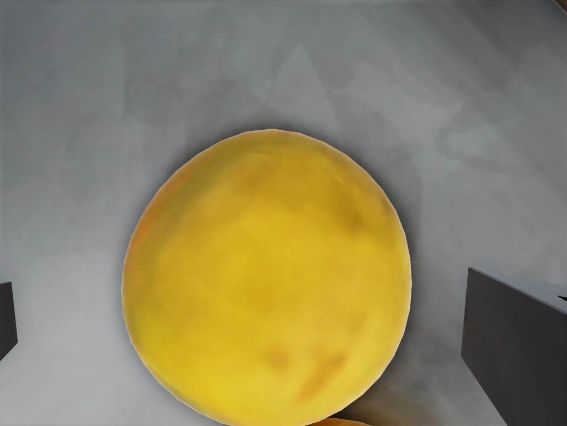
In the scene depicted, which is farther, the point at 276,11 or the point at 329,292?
the point at 276,11

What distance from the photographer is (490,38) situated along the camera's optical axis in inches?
6.31

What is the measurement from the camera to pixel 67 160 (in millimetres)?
162

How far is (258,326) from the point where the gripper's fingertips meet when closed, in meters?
0.028

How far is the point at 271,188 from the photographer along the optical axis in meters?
0.129

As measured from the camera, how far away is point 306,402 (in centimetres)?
13.2

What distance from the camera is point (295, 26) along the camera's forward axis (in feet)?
0.526

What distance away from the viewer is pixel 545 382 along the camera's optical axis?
0.246 feet

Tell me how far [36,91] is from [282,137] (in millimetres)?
71

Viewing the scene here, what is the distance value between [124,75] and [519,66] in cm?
10.4

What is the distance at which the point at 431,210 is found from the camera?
162mm

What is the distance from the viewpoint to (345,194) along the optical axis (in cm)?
13.3

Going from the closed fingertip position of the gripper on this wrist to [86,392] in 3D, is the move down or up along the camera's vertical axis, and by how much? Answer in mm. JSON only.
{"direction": "down", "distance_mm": 32}

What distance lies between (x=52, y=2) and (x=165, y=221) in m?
0.073

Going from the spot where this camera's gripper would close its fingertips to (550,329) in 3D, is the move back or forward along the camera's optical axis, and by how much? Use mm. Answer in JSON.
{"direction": "back", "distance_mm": 25}

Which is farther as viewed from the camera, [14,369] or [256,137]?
[14,369]

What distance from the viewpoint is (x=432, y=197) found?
0.532 feet

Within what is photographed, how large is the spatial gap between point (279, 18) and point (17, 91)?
0.072m

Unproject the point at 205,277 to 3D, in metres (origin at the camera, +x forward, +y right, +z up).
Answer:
(0.126, -0.016, -0.013)

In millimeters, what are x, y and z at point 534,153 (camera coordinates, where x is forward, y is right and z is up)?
(161, 66, 16)

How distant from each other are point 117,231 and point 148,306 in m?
0.039

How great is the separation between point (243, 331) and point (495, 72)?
95 millimetres

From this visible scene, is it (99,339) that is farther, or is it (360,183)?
(99,339)

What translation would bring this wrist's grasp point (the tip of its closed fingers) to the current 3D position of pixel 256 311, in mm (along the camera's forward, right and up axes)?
(26, 2, -4)

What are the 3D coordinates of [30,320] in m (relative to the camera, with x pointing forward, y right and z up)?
(0.164, -0.068, -0.029)
